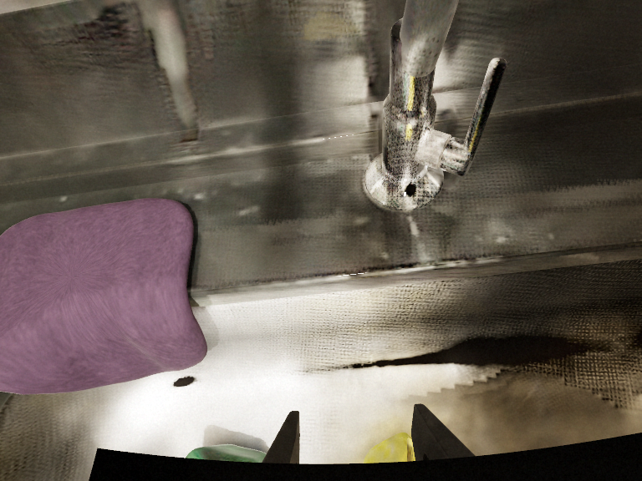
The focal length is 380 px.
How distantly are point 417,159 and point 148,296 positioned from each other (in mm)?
175

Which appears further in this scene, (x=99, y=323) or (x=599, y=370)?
(x=599, y=370)

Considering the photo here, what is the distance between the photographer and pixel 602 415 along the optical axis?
0.275 metres

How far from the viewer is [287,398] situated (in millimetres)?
308

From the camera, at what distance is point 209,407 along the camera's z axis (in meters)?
0.312

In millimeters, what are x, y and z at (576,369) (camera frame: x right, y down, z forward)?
(195, 99, 290)

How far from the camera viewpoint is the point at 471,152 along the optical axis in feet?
0.659

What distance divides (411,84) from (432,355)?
0.212 meters

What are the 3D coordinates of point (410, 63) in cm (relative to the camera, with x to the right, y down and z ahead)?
(4.0, -7.8, 16.7)

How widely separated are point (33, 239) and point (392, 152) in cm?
24.3

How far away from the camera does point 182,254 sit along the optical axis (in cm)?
23.5

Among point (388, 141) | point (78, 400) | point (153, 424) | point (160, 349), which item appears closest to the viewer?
point (388, 141)

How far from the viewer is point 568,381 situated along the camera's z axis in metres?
0.287

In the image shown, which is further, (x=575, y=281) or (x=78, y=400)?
(x=78, y=400)

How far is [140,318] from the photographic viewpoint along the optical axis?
0.224 meters

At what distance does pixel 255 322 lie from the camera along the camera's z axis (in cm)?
27.9

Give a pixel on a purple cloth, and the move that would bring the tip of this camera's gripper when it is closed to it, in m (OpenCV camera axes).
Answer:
(79, 269), offset (-0.161, -0.044, 0.104)

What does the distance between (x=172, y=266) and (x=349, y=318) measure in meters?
0.129
